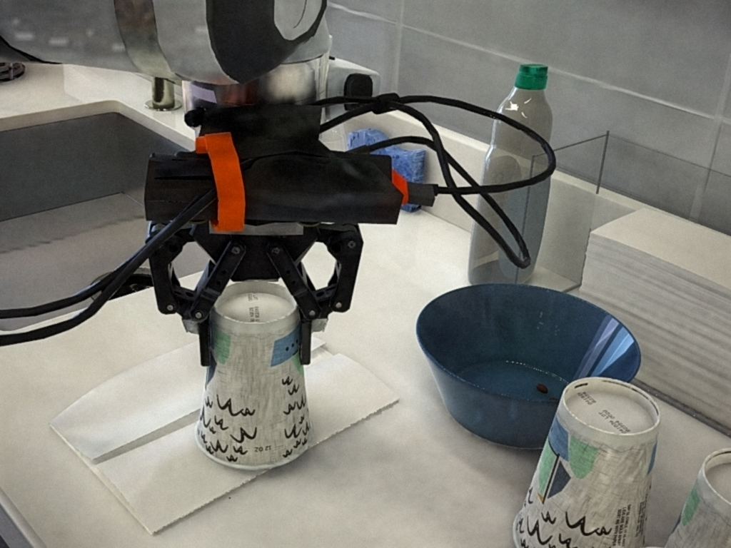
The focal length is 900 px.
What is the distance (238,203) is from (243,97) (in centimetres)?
7.5

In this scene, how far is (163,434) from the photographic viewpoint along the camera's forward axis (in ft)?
2.233

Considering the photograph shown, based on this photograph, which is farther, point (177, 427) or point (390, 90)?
point (390, 90)

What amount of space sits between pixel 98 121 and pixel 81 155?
0.190 feet

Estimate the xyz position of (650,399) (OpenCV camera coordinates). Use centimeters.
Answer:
(17.7, 7.8, 56.2)

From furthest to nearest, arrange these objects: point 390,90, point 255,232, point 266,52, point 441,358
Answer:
point 390,90, point 441,358, point 255,232, point 266,52

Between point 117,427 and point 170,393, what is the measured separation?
0.056 m

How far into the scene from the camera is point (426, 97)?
0.571m

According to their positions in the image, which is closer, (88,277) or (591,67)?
(591,67)

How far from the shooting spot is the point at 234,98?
1.671 ft

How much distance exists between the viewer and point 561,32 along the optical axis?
0.894 m

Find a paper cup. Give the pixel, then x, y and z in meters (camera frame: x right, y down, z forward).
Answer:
[620, 443], at (0.149, 0.099, 0.529)

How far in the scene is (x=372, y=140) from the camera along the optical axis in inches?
42.79

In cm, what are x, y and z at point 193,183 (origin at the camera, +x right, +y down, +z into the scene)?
(-9.0, -4.8, 47.5)

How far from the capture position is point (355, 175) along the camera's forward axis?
0.487 metres

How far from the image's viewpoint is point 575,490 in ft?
1.800

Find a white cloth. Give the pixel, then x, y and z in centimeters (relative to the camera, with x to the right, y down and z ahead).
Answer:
(135, 415), at (-17.7, 10.9, 69.6)

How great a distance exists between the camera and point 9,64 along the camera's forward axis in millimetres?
1436

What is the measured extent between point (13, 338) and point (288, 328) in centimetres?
23.3
